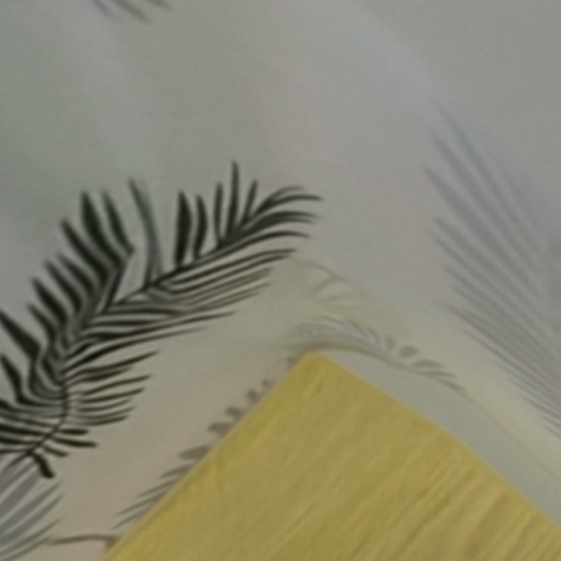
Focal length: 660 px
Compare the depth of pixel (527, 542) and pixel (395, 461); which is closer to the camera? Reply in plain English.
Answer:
Looks like pixel (527, 542).
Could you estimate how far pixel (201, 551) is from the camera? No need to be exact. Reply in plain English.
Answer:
Pixel (201, 551) sits about 43 cm away.
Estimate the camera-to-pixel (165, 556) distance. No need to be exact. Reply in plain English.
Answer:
That's 44 cm.
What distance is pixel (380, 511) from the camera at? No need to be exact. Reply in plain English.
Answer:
40 cm.
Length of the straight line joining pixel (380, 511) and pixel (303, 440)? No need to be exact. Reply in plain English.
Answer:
~8 cm
